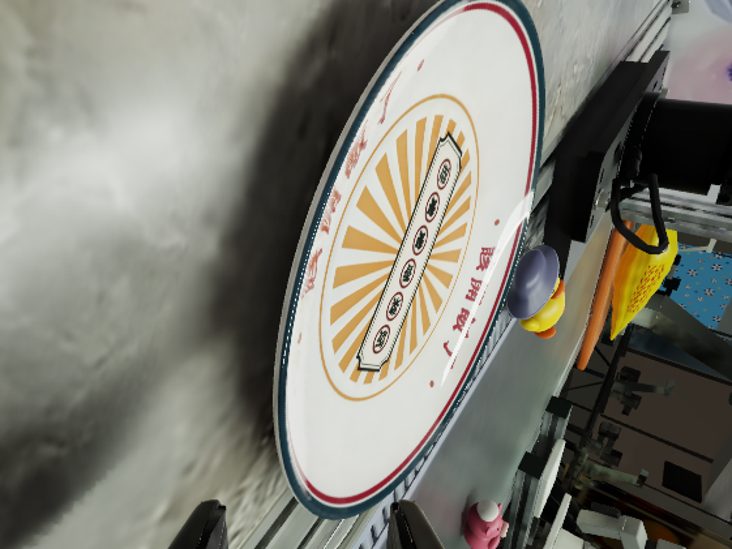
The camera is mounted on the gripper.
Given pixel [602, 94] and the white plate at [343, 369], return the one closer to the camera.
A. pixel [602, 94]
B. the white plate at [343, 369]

B

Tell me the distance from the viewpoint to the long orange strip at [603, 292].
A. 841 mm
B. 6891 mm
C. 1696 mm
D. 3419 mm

A

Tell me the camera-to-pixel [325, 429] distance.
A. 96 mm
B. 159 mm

B

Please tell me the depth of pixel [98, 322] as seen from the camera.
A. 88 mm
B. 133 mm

A

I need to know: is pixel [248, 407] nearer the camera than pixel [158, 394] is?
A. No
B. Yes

A

